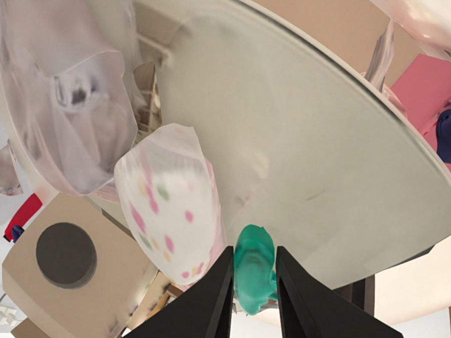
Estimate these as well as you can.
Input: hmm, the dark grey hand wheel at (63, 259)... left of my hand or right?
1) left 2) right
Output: 1) left
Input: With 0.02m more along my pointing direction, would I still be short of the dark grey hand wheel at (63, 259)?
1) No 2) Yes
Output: 1) No
